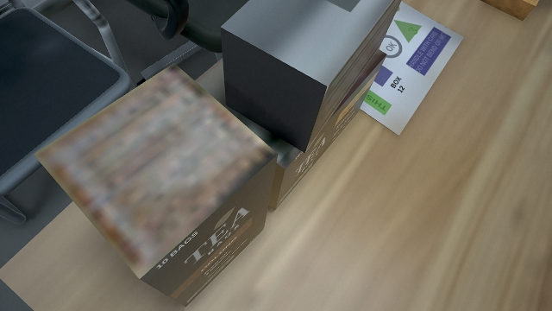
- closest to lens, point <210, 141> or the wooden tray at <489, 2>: point <210, 141>
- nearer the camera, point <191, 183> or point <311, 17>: point <191, 183>
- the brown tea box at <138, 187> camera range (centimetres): 17.9
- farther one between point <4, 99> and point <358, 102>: point <4, 99>
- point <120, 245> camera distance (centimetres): 16.6
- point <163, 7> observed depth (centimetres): 92.3
